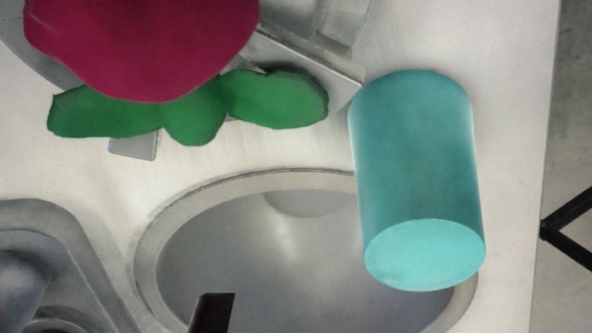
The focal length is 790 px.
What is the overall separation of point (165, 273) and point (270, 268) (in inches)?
2.97

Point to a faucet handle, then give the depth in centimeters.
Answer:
(12,302), 33.1 centimeters

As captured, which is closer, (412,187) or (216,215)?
(412,187)

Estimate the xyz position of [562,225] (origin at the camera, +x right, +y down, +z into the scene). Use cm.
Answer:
(27.6, 6.1, 81.4)

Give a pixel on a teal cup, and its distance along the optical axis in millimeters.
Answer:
(435, 241), 250 millimeters

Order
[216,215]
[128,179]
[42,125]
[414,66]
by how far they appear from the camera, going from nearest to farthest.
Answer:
1. [414,66]
2. [42,125]
3. [128,179]
4. [216,215]

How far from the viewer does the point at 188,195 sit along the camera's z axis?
335mm

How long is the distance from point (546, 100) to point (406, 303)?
0.17m

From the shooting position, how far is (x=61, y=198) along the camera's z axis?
342 mm

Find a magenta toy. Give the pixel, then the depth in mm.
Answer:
[117,40], 193 mm

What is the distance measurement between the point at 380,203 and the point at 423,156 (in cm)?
2.1

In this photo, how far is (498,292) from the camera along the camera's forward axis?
1.263ft

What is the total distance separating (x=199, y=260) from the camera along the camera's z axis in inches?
16.64

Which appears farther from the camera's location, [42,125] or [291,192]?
[291,192]

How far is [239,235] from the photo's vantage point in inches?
17.24

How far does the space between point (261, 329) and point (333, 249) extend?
60 millimetres

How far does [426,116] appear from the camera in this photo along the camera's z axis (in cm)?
26.9

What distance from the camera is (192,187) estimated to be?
33.5cm

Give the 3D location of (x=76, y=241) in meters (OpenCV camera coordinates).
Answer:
(-0.098, 0.033, 0.350)

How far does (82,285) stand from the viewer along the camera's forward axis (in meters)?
0.36
